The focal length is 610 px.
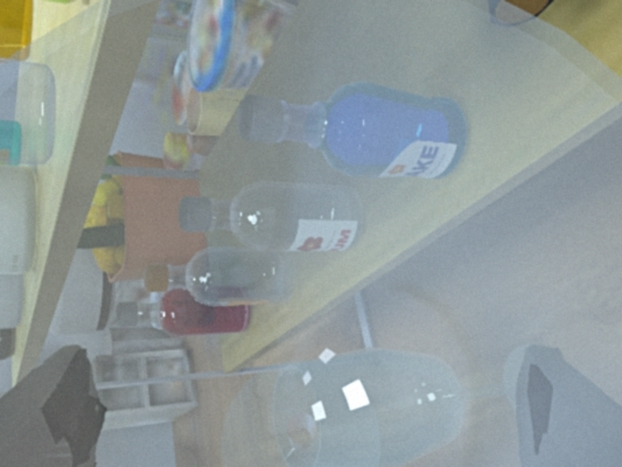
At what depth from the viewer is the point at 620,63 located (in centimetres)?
21.6

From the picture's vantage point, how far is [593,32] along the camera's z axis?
22.6 cm

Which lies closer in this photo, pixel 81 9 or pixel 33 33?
pixel 81 9

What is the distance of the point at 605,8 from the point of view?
8.72 inches

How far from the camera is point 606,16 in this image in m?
0.221

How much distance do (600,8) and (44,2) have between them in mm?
225

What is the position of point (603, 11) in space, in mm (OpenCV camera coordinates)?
(106, -80, 222)

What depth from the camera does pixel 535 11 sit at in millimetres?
203

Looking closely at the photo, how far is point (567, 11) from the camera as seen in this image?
0.773 feet

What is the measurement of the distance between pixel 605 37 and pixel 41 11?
0.239m

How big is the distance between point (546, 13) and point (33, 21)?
0.837 feet

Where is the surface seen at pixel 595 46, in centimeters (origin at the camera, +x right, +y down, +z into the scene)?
(10.4, -6.8, 22.5)

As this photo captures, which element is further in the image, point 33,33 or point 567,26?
point 33,33

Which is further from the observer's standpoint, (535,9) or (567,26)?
(567,26)

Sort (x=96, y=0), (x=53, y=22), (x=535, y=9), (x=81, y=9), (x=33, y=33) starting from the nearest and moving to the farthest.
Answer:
(x=96, y=0), (x=81, y=9), (x=535, y=9), (x=53, y=22), (x=33, y=33)

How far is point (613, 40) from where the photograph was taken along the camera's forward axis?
21.8 cm

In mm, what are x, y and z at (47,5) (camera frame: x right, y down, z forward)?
(-110, -95, 255)

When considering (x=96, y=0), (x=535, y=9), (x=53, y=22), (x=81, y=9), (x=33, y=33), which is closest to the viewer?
(x=96, y=0)

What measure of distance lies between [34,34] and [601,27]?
0.875 feet

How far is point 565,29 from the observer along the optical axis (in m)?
0.236

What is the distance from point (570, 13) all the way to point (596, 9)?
12mm

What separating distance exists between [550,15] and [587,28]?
0.020 metres

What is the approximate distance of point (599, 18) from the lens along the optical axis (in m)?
0.224
